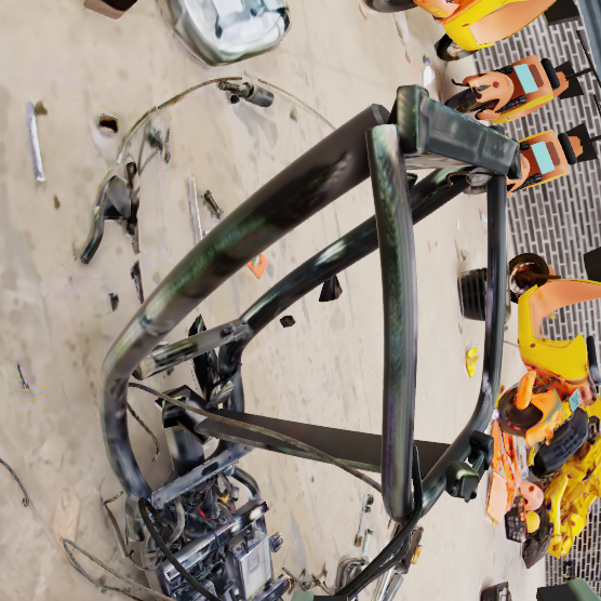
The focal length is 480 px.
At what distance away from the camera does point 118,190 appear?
634mm

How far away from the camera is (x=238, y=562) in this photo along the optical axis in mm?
626

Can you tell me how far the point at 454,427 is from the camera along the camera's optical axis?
1933mm

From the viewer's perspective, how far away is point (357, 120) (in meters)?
0.238

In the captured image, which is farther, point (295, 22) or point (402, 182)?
point (295, 22)

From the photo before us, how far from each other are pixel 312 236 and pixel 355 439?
2.415 feet

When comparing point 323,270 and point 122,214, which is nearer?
point 323,270

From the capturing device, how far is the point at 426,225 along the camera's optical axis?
1903 mm

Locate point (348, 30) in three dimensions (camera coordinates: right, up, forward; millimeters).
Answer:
(132, 908, 1450)

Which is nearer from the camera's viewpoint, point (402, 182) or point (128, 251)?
point (402, 182)

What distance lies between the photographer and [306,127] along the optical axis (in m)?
1.142

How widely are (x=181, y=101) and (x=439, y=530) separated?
5.431ft

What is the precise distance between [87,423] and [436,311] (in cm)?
154.7

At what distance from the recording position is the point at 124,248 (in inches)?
25.89

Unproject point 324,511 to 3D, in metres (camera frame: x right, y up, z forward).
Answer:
(0.044, -0.466, 0.999)

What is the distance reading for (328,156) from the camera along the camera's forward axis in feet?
0.812

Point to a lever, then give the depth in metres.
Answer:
[109, 208], 0.619 metres

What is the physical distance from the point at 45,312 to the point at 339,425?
2.470ft
